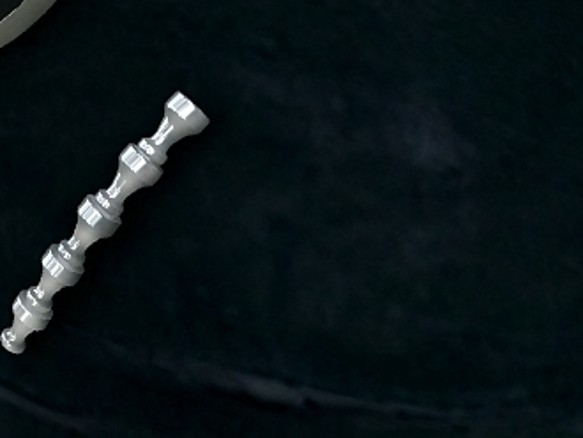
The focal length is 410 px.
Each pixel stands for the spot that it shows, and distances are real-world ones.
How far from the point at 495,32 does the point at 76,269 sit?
127 mm

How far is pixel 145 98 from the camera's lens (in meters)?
0.100

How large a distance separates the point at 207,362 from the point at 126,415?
1.13 inches

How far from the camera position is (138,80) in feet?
0.330

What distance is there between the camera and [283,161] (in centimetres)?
9.7

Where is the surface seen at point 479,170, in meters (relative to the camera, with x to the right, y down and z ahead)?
(0.046, -0.013, 0.094)

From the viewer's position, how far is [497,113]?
95 millimetres

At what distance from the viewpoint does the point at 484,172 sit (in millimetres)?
94

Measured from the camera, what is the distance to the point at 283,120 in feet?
0.320

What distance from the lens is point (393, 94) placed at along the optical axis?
9.7cm

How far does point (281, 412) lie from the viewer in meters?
0.092

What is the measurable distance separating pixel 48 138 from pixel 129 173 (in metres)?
0.036

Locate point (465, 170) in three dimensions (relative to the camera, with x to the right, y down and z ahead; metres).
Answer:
(0.042, -0.012, 0.094)

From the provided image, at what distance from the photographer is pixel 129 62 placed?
0.101m

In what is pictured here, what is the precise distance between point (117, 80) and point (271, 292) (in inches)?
2.75

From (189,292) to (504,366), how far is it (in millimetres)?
81

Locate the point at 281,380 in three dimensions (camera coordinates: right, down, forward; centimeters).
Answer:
(-0.3, 3.8, 9.2)

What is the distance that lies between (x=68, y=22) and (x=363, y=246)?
10.9 cm
